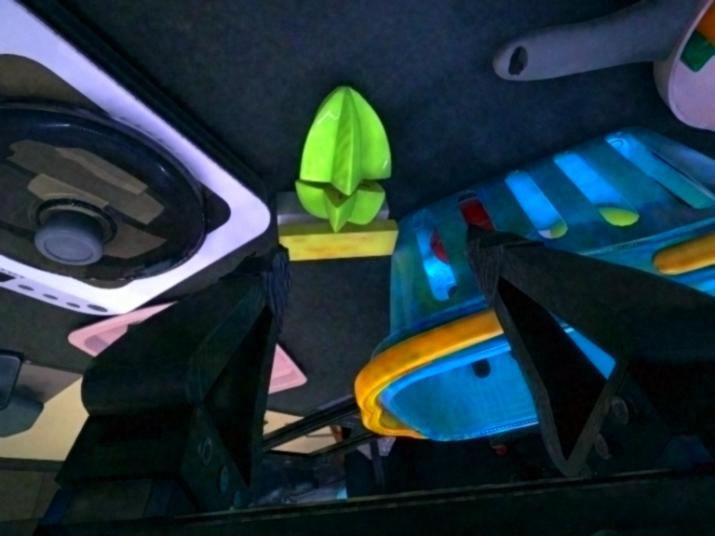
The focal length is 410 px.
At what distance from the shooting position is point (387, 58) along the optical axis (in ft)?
0.668

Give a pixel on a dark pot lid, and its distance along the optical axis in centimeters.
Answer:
(62, 201), 18.3 centimeters

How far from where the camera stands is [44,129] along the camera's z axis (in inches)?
6.30

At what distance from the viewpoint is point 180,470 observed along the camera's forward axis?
65 millimetres

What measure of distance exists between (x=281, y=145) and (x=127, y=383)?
0.186 m

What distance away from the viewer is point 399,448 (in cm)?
75.6

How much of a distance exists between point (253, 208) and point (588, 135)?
217 millimetres

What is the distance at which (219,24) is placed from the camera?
180mm

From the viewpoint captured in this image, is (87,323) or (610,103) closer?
(610,103)

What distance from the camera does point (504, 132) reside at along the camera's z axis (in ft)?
0.826

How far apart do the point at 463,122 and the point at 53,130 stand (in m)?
0.202

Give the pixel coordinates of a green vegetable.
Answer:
(351, 145)

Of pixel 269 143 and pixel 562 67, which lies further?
pixel 269 143

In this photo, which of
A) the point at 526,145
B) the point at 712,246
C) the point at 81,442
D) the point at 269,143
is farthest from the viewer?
the point at 526,145

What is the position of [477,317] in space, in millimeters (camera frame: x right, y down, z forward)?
(55, 23, 188)

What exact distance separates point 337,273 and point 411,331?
146mm

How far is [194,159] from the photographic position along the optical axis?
194 millimetres

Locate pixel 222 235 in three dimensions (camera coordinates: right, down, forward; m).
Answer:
(-0.079, -0.019, 0.238)

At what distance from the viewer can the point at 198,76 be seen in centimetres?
19.7
